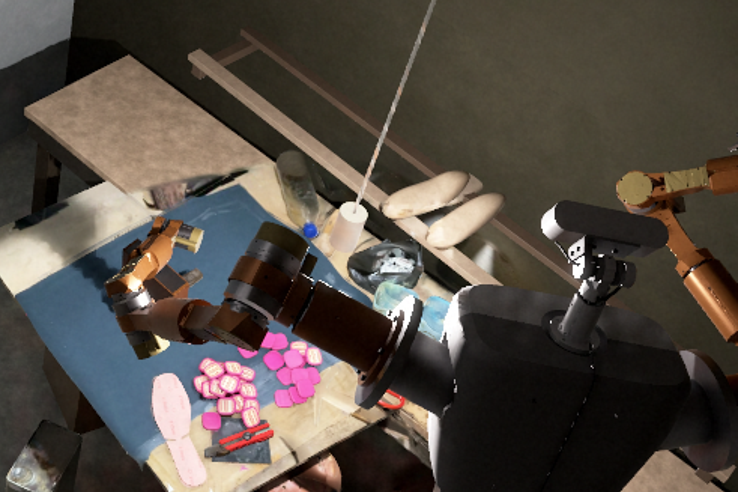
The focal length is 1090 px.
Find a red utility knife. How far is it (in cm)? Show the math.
Location: (250, 438)
Edges: (204, 454), (271, 429)
Apparent span = sqrt((271 - 204)**2 + (454 - 429)**2) = 72 px
Real span ~ 15.3 cm
Distance from the camera = focal length * real span / apparent span = 1090 * 15.3 / 72 = 231.6 cm
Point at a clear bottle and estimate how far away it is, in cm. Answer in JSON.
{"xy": [298, 187], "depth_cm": 270.0}
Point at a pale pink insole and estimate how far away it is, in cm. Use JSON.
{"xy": [169, 411], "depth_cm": 224.1}
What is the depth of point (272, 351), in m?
2.392
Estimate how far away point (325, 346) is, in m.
1.473
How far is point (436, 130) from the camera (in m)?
2.568
